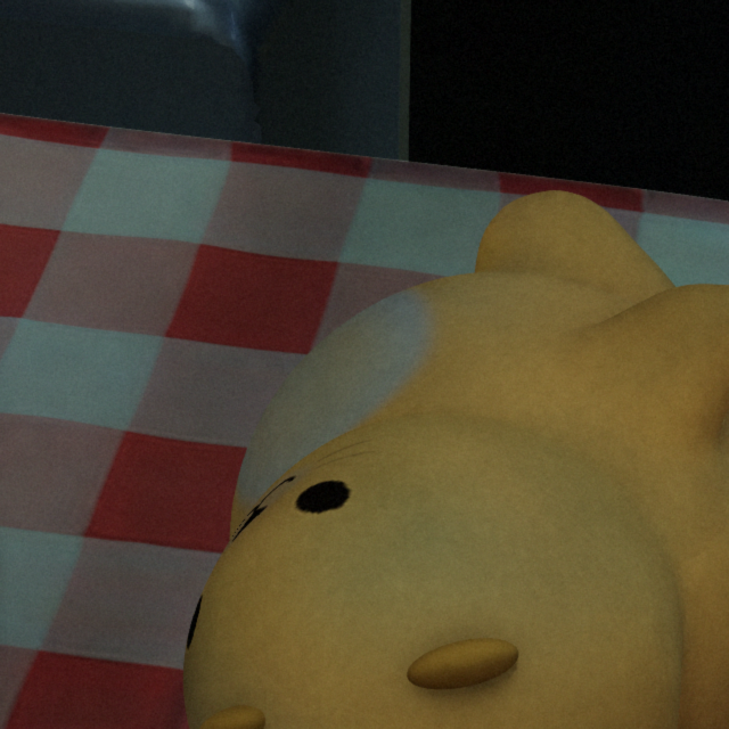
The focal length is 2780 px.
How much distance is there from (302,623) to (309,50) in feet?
1.973

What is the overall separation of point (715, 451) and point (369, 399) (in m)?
0.071

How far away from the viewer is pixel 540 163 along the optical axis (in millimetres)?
965

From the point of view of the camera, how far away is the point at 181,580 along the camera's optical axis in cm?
67.9

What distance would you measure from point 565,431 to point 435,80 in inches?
16.68

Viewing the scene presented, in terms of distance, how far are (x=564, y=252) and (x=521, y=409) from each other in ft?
0.252

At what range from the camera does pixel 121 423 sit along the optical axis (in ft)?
2.373

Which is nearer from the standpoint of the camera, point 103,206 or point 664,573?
point 664,573

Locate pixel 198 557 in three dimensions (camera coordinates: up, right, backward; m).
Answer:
(-0.048, -0.041, -0.685)

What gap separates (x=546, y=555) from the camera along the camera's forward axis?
1.609 feet

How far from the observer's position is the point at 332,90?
1111 millimetres

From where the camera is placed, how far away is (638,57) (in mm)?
930

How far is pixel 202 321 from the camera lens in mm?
757

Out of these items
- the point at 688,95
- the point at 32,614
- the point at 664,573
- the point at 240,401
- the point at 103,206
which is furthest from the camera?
the point at 688,95

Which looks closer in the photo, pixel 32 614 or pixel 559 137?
pixel 32 614

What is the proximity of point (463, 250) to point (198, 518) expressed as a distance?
0.428 feet

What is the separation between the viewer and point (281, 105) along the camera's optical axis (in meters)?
1.035

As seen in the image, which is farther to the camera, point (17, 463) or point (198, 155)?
point (198, 155)

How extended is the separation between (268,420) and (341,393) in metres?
0.026

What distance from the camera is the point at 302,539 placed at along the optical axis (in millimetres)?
493

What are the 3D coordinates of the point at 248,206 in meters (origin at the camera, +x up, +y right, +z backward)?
(0.045, -0.033, -0.795)

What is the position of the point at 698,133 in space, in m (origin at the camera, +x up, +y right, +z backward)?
(0.078, 0.113, -0.943)

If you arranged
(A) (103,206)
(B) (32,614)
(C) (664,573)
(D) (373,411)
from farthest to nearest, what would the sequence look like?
1. (A) (103,206)
2. (B) (32,614)
3. (D) (373,411)
4. (C) (664,573)
